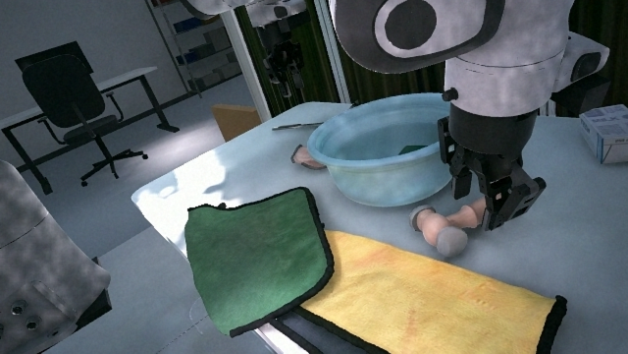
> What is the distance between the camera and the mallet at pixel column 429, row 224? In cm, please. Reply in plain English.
As far as I can tell, the mallet at pixel column 429, row 224 is 44.1 centimetres from the camera.
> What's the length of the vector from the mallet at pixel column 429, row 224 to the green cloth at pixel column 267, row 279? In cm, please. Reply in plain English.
The mallet at pixel column 429, row 224 and the green cloth at pixel column 267, row 279 are 20.8 centimetres apart.
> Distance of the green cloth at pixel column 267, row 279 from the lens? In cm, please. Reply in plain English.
From the lens, the green cloth at pixel column 267, row 279 is about 46.0 centimetres away.
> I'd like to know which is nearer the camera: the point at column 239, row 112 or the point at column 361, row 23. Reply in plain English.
Looking at the point at column 239, row 112 and the point at column 361, row 23, what sits nearer the lens is the point at column 361, row 23.
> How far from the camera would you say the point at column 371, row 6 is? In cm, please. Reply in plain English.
Looking through the camera, the point at column 371, row 6 is about 23.3 centimetres away.
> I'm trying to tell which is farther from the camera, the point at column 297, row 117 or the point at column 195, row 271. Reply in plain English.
Of the point at column 297, row 117 and the point at column 195, row 271, the more remote from the camera is the point at column 297, row 117.
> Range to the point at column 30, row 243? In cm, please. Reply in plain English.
From the viewpoint of this photo, the point at column 30, row 243 is 49.5 centimetres away.
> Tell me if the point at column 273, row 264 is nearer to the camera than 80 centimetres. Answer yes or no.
yes
